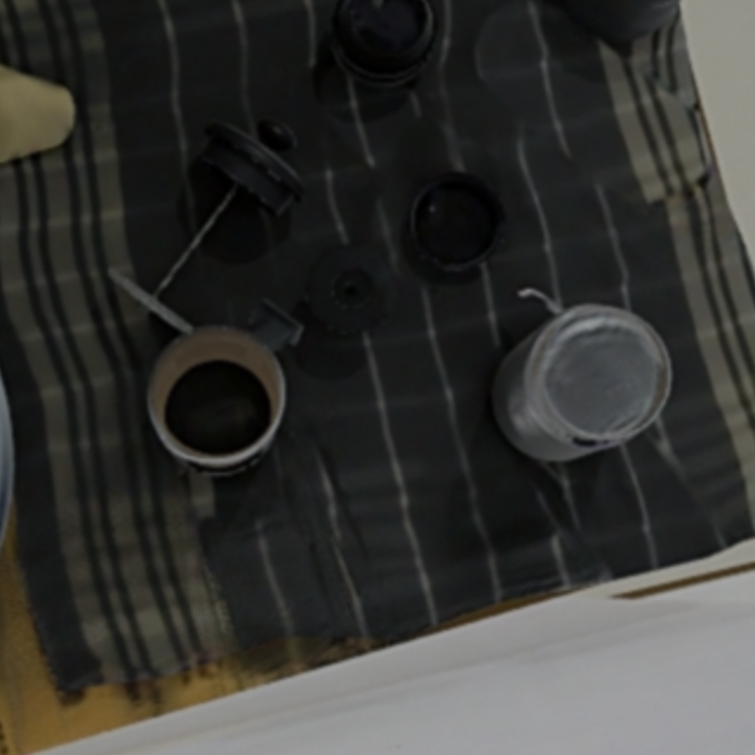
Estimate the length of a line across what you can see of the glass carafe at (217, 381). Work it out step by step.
Physical size ~ 7.2 cm
Opposite edges: (153, 366), (284, 398)
Apparent size = sqrt((284 - 153)**2 + (398 - 366)**2) = 135 px
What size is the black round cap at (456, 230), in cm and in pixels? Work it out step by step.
Physical size ~ 6.0 cm
Opposite edges: (456, 171), (456, 269)
Apparent size = 269 - 171 = 98 px
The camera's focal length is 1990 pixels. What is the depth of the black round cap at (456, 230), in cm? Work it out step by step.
Depth = focal length * physical size / apparent size = 1990 * 6.0 / 98 = 121.8 cm
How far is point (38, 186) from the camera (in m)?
1.207
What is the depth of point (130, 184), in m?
1.212
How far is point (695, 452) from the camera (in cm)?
121.6
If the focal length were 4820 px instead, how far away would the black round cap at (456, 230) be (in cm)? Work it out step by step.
Depth = focal length * physical size / apparent size = 4820 * 6.0 / 98 = 295.1 cm
